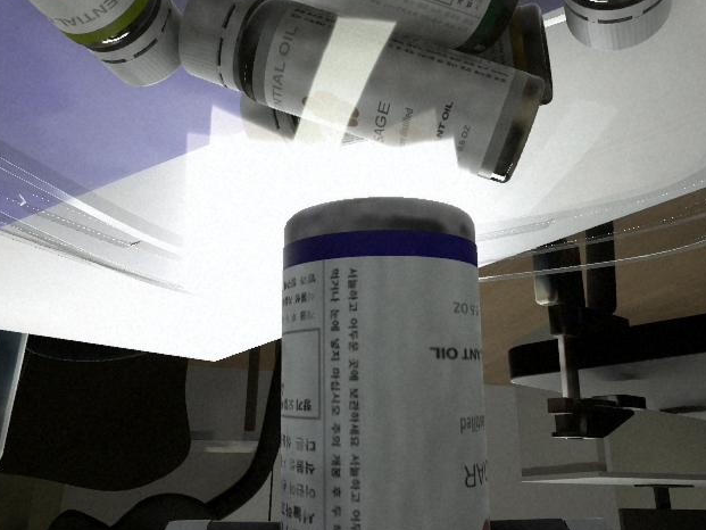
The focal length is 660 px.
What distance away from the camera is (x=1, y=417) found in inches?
24.99

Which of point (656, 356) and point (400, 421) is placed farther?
point (656, 356)

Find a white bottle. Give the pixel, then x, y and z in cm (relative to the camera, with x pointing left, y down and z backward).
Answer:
(393,270), at (-0.4, 0.1, -6.8)

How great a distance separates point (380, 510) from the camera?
0.064m

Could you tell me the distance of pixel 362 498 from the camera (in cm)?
6.5

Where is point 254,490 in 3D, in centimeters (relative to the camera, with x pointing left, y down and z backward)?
(22.1, 50.4, -146.4)

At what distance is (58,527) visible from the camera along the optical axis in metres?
1.304

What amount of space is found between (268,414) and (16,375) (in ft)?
2.916

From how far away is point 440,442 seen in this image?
0.066 meters

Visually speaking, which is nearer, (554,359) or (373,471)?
(373,471)

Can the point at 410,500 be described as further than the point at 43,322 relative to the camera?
No

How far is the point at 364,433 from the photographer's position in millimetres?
66

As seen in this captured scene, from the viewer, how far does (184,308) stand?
424mm

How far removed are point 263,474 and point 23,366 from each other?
1.839 ft

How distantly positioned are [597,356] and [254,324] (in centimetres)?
24.2

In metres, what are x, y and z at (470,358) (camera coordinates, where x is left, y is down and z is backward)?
(-0.013, 0.010, -0.071)

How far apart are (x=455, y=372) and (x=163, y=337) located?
1.503 ft

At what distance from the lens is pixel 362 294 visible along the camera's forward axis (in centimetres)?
6.8
